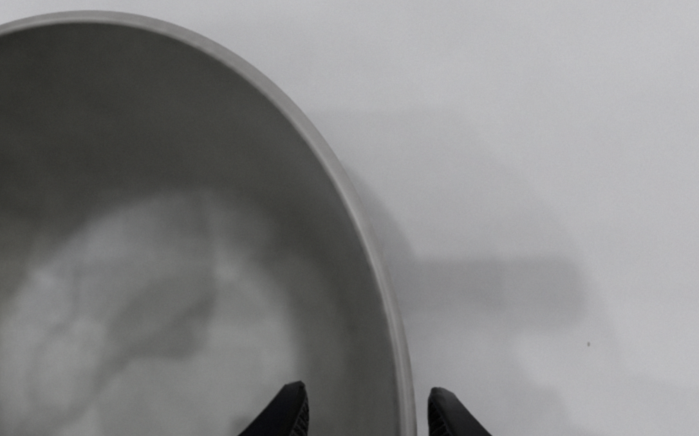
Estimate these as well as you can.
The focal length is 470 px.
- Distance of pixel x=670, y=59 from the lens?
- 7.0 inches
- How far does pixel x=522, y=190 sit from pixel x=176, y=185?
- 5.5 inches
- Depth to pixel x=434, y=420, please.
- 3.9 inches
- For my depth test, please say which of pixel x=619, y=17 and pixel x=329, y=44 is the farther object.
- pixel x=329, y=44
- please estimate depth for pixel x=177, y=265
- 8.3 inches
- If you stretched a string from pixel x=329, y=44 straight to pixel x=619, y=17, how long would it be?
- 4.7 inches
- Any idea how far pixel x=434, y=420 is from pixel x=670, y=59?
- 6.4 inches
